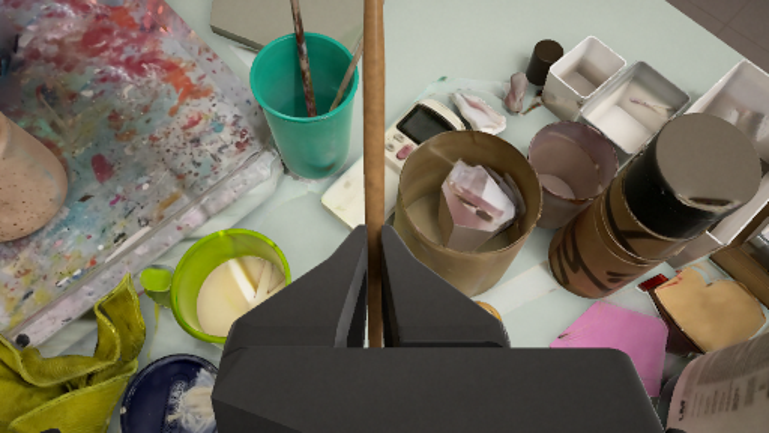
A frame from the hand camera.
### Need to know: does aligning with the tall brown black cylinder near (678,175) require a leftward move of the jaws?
no

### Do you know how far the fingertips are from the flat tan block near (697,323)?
The gap from the gripper tips to the flat tan block near (697,323) is around 17.1 inches.

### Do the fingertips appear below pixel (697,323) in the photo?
No.

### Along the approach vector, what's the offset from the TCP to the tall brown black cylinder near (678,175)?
The remaining forward travel before the fingers are even with the tall brown black cylinder near (678,175) is 6.0 inches.

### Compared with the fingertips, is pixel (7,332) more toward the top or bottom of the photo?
Pixel (7,332) is nearer the bottom of the photo than the fingertips.

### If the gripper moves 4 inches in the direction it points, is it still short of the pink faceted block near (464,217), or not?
yes

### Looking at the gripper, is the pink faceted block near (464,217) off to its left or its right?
To line up with the pink faceted block near (464,217), the gripper must shift right.

